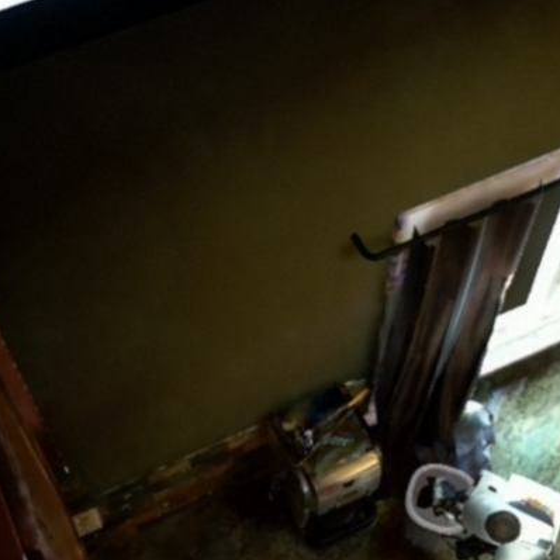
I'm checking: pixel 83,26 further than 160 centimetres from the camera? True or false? false
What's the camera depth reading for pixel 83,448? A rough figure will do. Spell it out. two hundred two centimetres
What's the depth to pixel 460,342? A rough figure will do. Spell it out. two hundred twenty-eight centimetres
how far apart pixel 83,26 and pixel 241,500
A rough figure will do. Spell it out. one hundred fifty-two centimetres
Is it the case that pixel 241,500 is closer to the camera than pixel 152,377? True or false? false
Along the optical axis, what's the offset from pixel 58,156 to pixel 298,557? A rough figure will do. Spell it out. one hundred seven centimetres
